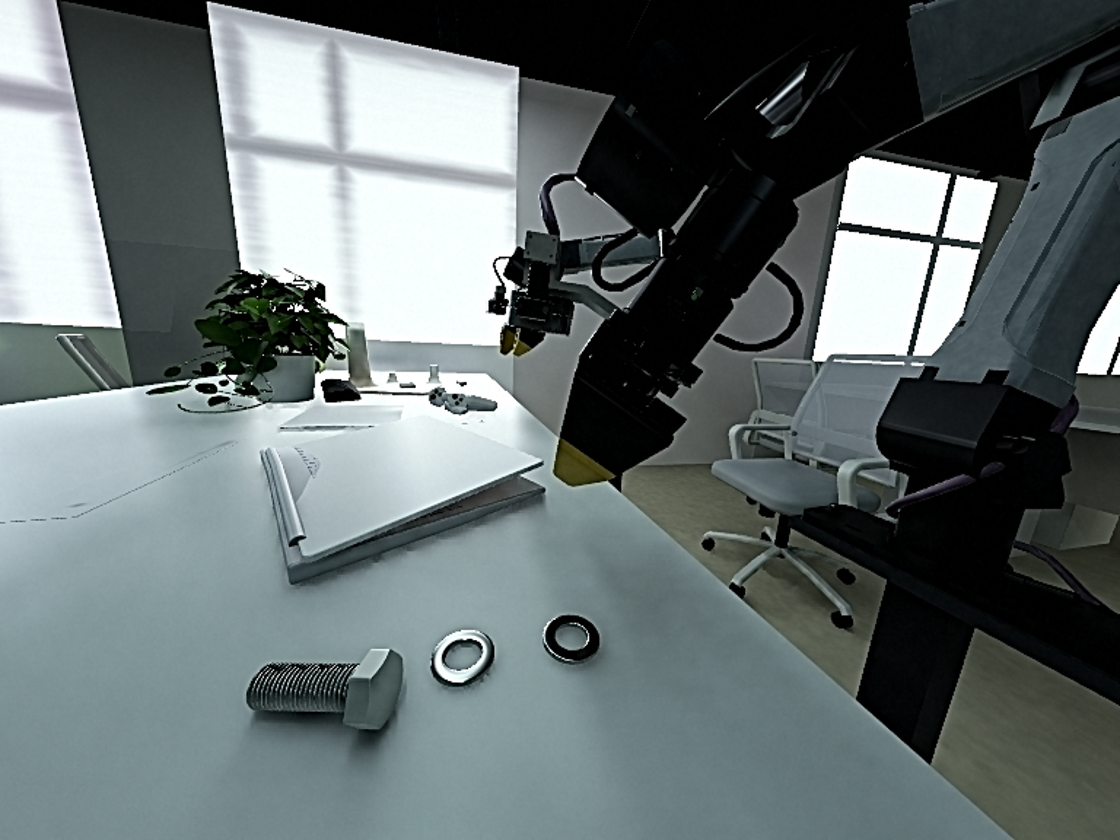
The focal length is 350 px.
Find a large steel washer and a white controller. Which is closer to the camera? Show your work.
Large steel washer: at (562, 655), depth ≈ 20.9 cm
White controller: at (463, 403), depth ≈ 95.7 cm
Compare the depths: 20.9 < 95.7
Closer to the camera: large steel washer
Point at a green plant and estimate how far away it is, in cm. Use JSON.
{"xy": [295, 371], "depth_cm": 96.4}
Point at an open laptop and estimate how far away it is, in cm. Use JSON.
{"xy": [343, 502], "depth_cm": 34.6}
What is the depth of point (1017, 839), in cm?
70.6
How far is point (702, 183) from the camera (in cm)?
19.2
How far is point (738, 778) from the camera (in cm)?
15.6
